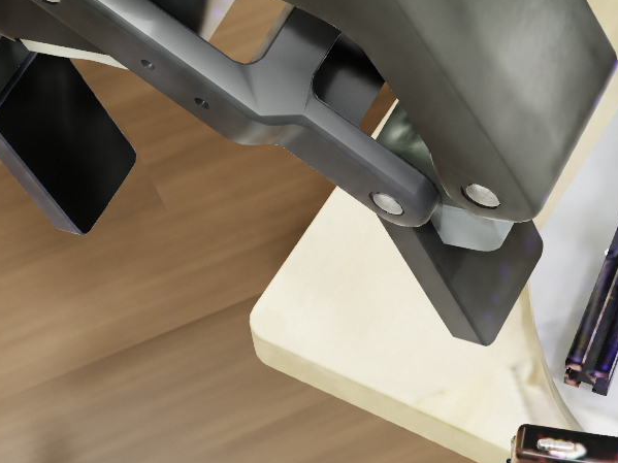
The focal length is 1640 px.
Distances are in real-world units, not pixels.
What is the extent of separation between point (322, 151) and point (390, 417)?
563 mm

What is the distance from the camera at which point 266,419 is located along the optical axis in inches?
64.08

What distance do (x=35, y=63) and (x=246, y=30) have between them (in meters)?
1.675

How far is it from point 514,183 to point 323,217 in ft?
2.044

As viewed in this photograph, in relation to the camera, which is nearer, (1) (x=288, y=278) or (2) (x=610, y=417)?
(2) (x=610, y=417)

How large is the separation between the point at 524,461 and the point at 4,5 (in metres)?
0.489

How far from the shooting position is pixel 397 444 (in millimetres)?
1597

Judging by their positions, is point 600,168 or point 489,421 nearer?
point 489,421

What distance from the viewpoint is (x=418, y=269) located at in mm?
256

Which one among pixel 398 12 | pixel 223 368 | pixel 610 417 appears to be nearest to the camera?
pixel 398 12

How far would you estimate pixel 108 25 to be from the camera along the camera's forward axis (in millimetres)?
223

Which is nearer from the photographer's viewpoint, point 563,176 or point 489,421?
point 489,421

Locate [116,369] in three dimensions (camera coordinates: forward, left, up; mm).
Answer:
(1679, 198, -142)

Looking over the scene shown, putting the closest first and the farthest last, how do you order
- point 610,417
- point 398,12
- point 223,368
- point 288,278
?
point 398,12 → point 610,417 → point 288,278 → point 223,368

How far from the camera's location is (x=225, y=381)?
166.0 cm

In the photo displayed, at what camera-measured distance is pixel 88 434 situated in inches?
64.32

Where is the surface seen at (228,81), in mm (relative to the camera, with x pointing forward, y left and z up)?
(225, 11, 20)

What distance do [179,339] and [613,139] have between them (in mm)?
922

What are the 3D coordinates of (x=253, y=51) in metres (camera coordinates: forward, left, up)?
(1.943, 0.066, 0.213)

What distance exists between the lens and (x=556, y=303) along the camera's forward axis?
77.7cm

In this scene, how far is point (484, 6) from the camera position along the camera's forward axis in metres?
0.202

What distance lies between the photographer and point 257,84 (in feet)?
0.743

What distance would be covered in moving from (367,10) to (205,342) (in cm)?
150.6
